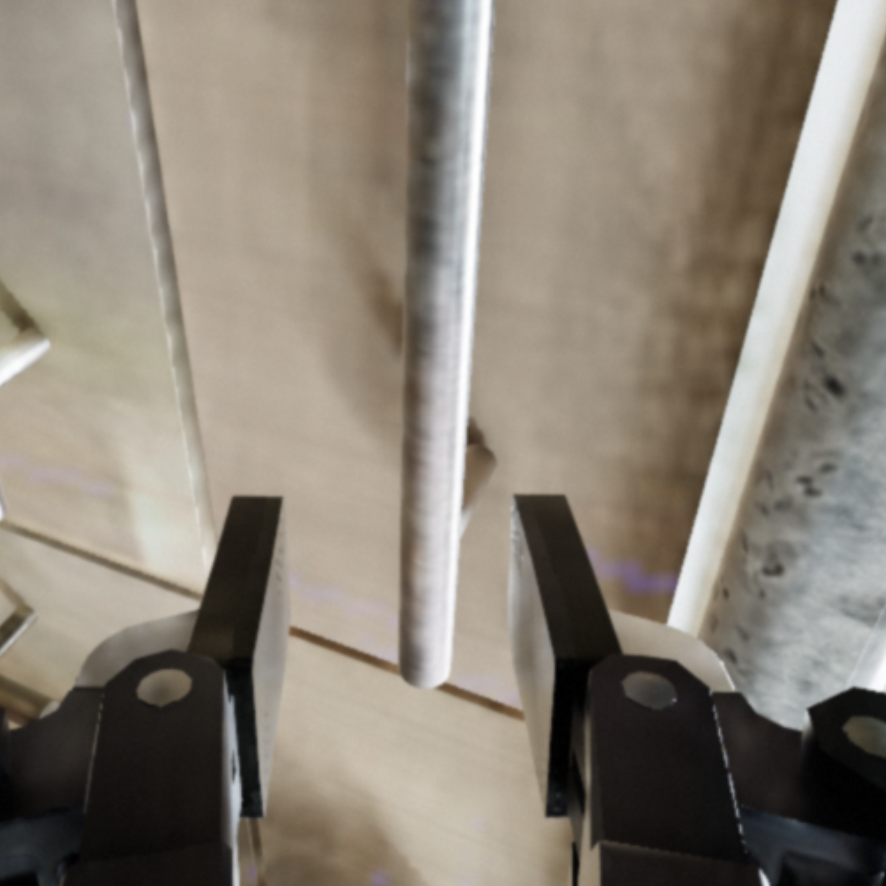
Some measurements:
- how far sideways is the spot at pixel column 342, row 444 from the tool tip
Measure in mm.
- Left: 13 mm
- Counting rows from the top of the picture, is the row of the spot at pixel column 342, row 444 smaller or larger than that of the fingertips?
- Smaller
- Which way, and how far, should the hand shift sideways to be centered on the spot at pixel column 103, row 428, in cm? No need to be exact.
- Left: 8 cm
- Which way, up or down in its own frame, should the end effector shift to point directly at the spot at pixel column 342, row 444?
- Down
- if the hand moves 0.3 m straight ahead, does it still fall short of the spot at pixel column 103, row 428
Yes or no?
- No
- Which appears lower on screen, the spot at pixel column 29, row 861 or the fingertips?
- The spot at pixel column 29, row 861
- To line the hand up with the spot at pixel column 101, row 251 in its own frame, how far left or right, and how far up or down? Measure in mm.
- Left: 72 mm, up: 20 mm
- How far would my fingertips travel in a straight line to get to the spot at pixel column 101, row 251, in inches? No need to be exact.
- 5 in
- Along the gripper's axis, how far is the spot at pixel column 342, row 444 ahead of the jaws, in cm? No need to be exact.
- 9 cm
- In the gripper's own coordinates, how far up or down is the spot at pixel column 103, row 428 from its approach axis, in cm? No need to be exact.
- Down: 4 cm
